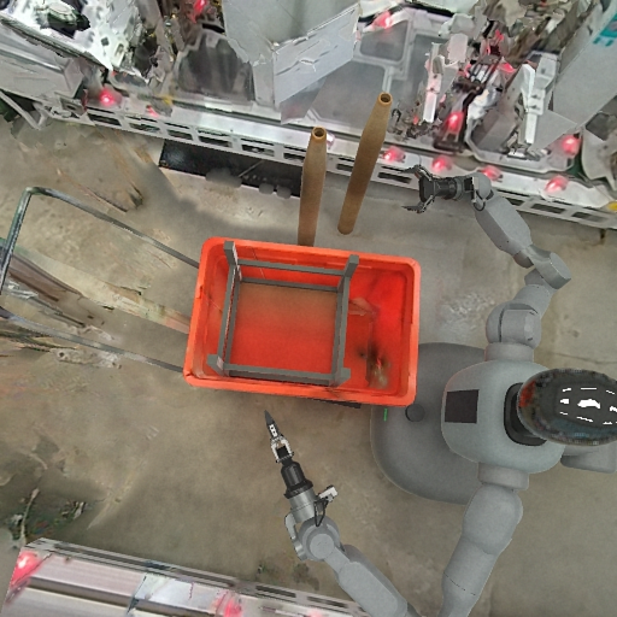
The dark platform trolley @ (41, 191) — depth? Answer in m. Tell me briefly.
Around 1.16 meters.
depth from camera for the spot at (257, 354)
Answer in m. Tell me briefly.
Roughly 1.62 meters.
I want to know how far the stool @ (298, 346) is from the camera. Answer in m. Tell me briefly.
Approximately 1.63 meters.
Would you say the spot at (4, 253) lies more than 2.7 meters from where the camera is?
no
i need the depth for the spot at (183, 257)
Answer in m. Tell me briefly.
1.56 meters, roughly.
